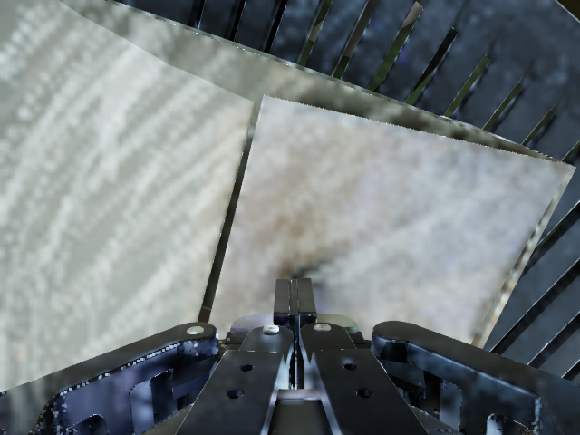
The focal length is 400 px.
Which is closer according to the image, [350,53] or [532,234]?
[532,234]

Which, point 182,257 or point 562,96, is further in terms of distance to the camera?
point 562,96

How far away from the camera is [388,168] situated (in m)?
0.14

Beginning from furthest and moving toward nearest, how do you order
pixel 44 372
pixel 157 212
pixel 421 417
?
pixel 44 372
pixel 157 212
pixel 421 417

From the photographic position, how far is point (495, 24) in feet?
0.75

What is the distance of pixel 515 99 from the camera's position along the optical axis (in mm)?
246

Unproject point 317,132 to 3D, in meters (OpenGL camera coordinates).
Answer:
(0.009, 0.028, -0.131)

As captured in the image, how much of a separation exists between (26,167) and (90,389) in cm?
13.6

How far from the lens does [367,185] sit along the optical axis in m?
0.14

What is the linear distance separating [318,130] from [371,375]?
8.2 centimetres

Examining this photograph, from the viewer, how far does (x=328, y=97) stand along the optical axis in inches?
5.57

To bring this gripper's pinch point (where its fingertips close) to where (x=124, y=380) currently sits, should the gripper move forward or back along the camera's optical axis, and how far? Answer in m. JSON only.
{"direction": "back", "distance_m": 0.069}

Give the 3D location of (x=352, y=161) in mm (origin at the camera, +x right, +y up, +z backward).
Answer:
(21, 19, -134)

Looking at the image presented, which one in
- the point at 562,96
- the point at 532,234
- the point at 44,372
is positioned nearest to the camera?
the point at 532,234

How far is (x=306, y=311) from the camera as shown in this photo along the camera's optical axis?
11.4 cm

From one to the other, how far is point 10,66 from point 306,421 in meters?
0.18

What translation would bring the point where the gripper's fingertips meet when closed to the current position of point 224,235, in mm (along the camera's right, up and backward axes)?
(-30, 27, -21)

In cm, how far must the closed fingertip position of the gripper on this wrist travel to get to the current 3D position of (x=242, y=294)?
2.1

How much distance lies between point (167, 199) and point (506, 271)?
13.7cm

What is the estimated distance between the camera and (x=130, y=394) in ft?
0.27

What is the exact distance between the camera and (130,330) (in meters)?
0.19

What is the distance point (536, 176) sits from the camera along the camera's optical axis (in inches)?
5.32

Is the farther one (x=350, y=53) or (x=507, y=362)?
(x=350, y=53)

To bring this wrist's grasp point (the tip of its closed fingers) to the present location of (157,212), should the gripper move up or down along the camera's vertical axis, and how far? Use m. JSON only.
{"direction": "up", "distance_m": 0.036}

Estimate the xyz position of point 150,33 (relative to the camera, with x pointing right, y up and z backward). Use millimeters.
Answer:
(-52, 69, -147)

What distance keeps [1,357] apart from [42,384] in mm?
173

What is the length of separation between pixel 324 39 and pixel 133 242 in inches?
6.87
